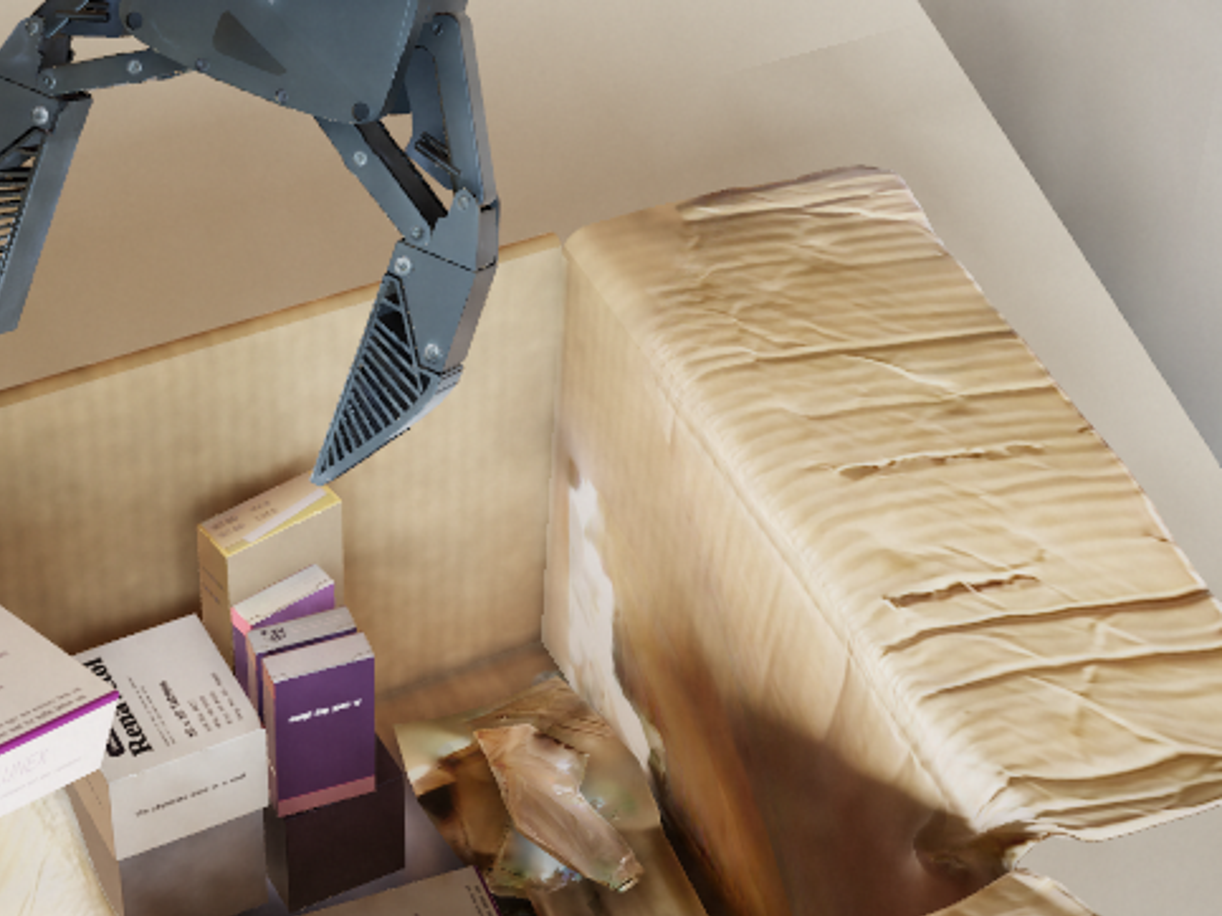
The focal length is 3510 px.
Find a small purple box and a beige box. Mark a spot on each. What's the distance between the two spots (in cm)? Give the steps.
Small purple box: at (302, 722), depth ≈ 129.8 cm
Beige box: at (309, 517), depth ≈ 130.3 cm
Difference in the image plane ≈ 7.6 cm
Depth difference = 130.3 - 129.8 = 0.5 cm
Distance = √(difference in the image plane² + depth difference²) = √(7.6² + 0.5²) = 7.6 cm
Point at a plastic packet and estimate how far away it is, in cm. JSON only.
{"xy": [557, 818], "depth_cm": 137.2}
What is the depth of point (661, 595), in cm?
133.2
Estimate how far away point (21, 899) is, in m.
1.10
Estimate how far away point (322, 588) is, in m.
1.31
